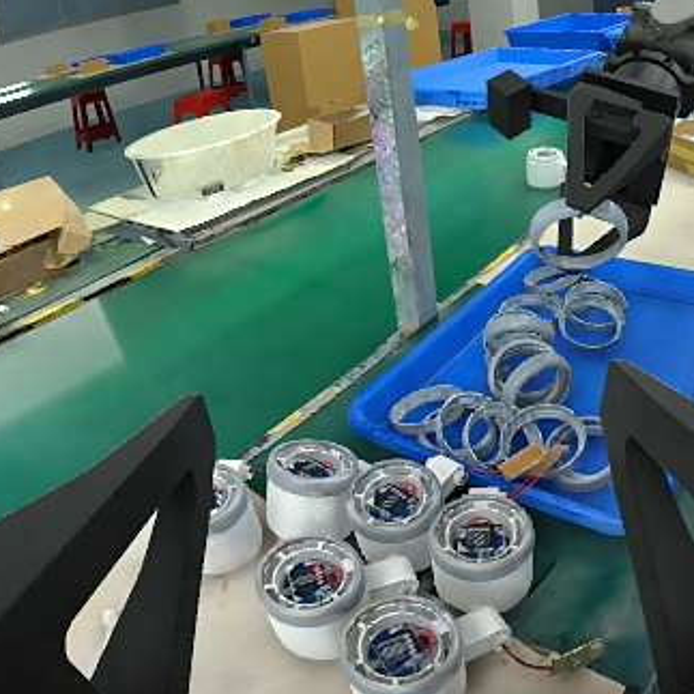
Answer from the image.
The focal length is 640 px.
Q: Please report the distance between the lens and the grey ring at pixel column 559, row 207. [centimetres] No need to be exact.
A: 34 cm.
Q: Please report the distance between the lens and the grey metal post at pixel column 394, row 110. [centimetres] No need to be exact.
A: 50 cm.
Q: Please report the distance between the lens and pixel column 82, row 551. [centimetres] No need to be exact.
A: 7 cm.
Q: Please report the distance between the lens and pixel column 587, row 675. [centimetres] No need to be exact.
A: 30 cm.
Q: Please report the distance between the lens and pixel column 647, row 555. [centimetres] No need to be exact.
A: 10 cm.
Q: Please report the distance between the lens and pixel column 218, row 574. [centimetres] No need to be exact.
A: 40 cm.
